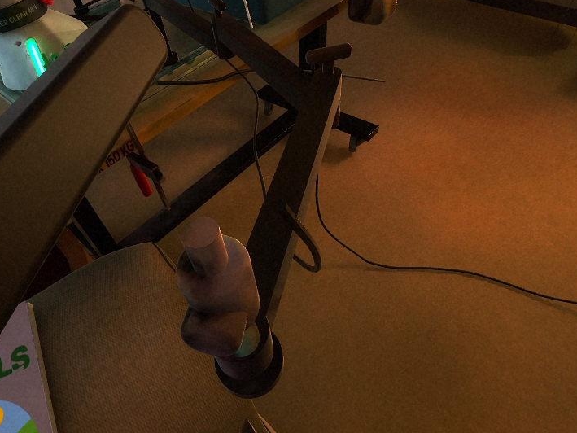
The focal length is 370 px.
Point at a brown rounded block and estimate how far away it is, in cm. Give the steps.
Pixel: (378, 2)
Opposite edges: (348, 1), (396, 7)
Size in pixels = sqrt((396 - 348)^2 + (7 - 1)^2) = 48 px
Real size: about 11.4 cm
Depth = focal length * real size / size in pixels = 370 * 11.4 / 48 = 87.9 cm
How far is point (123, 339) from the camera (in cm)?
42.8
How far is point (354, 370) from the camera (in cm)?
100.8
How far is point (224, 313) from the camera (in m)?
0.12
